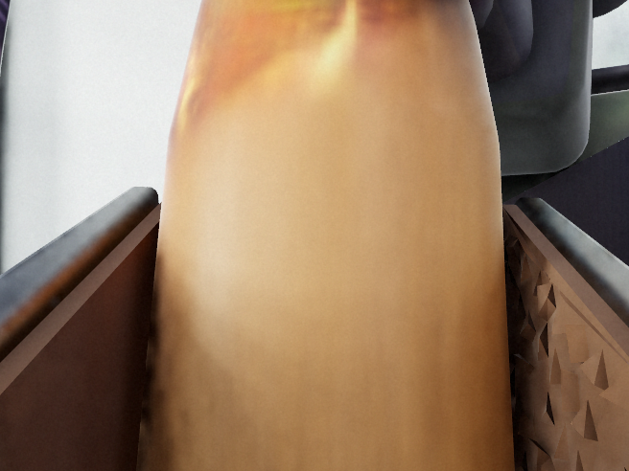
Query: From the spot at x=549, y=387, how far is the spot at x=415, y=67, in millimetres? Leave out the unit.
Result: 34
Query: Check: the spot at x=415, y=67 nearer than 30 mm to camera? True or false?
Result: false
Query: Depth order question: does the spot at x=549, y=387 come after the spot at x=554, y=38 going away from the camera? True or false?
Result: false
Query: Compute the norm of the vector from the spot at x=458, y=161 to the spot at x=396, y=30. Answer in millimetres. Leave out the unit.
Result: 14
